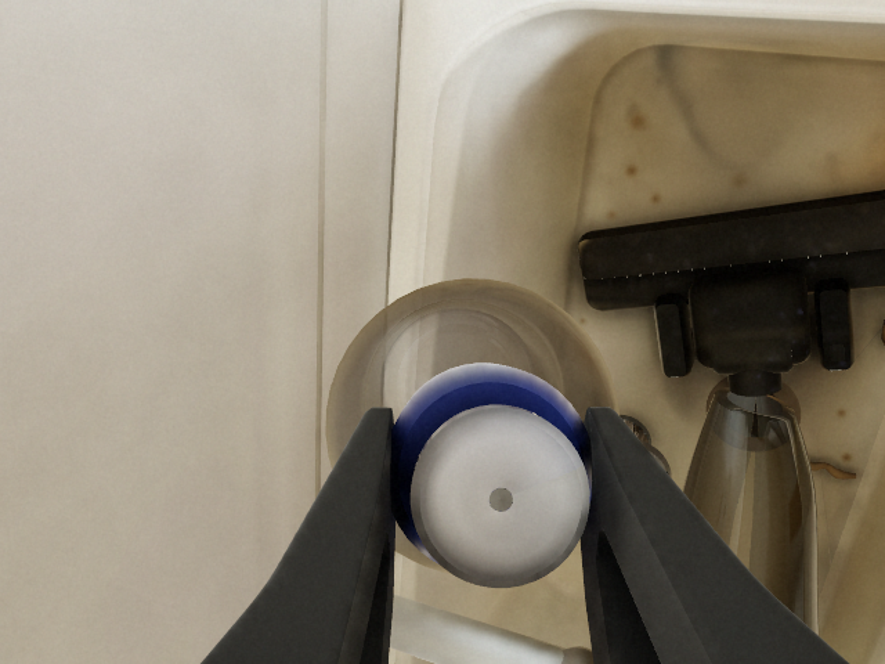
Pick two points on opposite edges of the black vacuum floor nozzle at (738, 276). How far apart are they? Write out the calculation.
Physical size ≈ 13.7 cm
Edges: (729, 211), (755, 396)
Size in pixels = √((755 - 729)² + (396 - 211)²) = 187 px
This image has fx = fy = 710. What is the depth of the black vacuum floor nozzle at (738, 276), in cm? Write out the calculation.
Distance = focal length · physical size / size in pixels = 710 · 13.7 / 187 = 52.0 cm
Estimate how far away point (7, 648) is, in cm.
18.4
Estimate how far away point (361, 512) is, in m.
0.069
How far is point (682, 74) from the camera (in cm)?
51.7
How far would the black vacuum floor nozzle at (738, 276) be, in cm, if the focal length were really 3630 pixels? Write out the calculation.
Distance = focal length · physical size / size in pixels = 3630 · 13.7 / 187 = 265.9 cm
